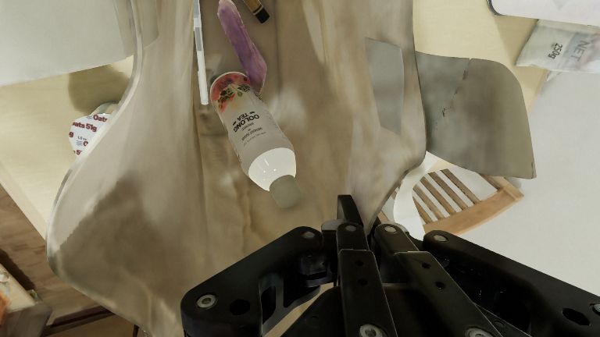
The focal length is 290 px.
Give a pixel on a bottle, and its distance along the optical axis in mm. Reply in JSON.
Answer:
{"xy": [233, 103], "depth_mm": 369}

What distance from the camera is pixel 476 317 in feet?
0.239

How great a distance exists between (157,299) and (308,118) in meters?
0.282

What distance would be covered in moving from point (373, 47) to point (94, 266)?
5.64 inches

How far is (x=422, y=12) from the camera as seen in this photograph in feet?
1.988

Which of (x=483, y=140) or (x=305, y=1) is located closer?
(x=483, y=140)

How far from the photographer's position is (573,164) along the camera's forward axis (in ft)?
2.655

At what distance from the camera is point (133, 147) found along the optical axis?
13.3 centimetres

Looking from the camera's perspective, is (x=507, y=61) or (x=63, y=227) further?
(x=507, y=61)

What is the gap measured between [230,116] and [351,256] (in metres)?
0.303

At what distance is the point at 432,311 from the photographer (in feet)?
0.254

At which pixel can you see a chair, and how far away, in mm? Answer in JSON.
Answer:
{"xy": [504, 202], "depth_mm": 947}

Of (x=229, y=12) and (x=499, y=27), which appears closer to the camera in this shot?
(x=229, y=12)

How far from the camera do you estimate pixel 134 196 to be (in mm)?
148

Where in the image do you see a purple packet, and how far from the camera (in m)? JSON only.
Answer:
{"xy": [257, 76], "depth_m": 0.387}

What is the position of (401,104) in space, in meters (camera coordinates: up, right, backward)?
(0.021, 0.033, -0.095)

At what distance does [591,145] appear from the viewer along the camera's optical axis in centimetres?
76.0

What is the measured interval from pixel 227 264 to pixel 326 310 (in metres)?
0.219

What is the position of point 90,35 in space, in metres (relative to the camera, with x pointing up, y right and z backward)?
(0.028, -0.044, -0.061)

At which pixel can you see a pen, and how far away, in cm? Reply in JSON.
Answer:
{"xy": [199, 47], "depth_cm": 38.5}

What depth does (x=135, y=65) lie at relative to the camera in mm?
76
